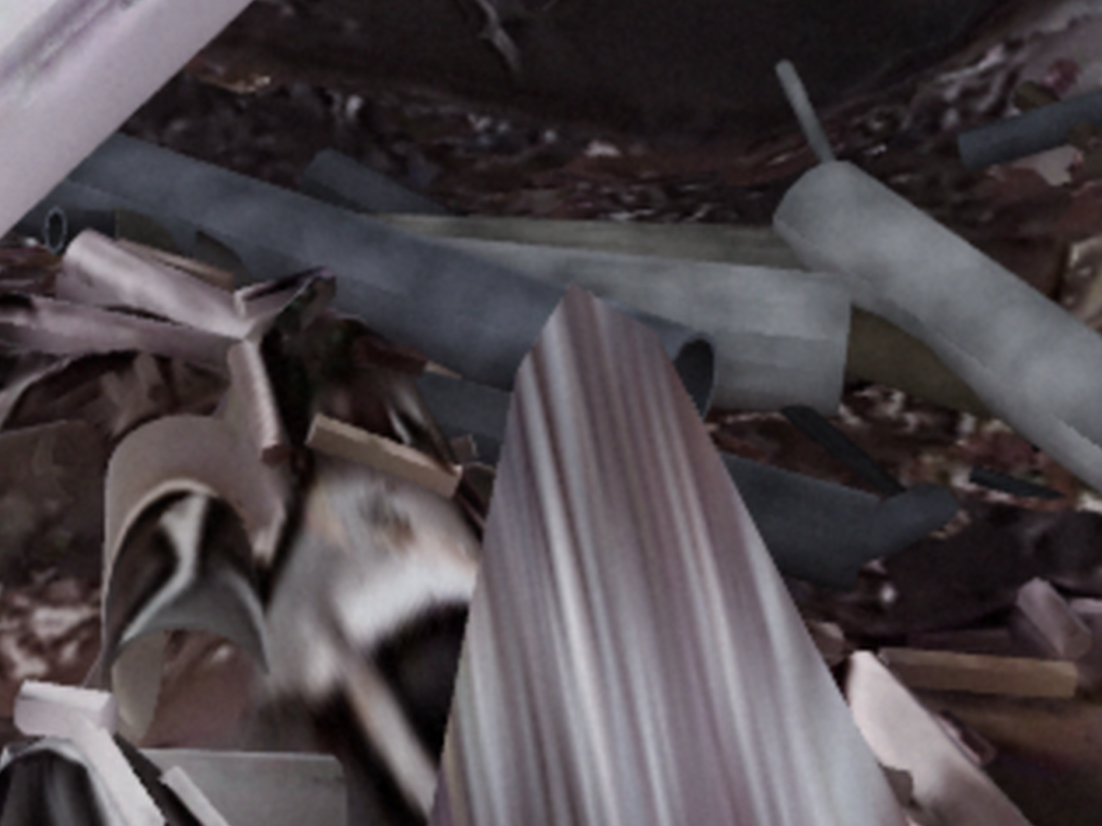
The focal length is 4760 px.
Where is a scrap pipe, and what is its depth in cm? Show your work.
Pixel: (190, 582)
Edge pixels: (105, 583), (254, 564)
Size in the image = sqrt((254 - 105)**2 + (583 - 564)**2) = 150 px
Actual size ~ 4.3 cm
Depth = focal length * actual size / size in the image = 4760 * 4.3 / 150 = 136.5 cm
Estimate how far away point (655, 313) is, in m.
1.612
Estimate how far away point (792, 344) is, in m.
1.605
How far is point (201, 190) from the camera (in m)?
1.649
